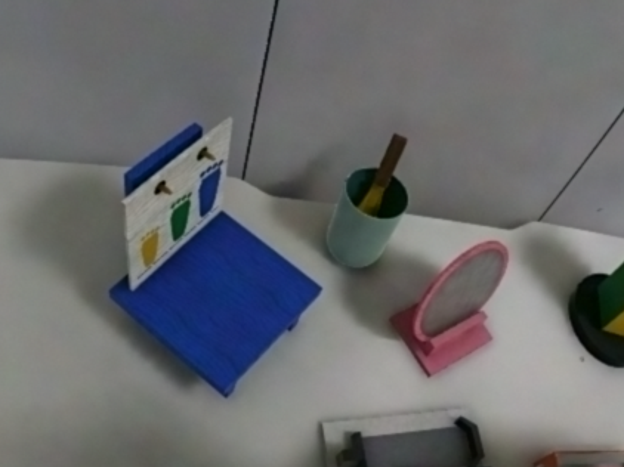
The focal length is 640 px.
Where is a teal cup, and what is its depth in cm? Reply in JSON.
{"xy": [365, 240], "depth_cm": 67.2}
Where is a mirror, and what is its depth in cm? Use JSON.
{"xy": [447, 308], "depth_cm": 65.1}
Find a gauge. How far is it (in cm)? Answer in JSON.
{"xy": [349, 452], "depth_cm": 60.2}
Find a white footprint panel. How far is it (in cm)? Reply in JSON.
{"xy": [188, 204], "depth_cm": 57.6}
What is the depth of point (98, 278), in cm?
68.9
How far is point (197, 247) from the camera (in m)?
0.645
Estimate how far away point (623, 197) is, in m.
0.753
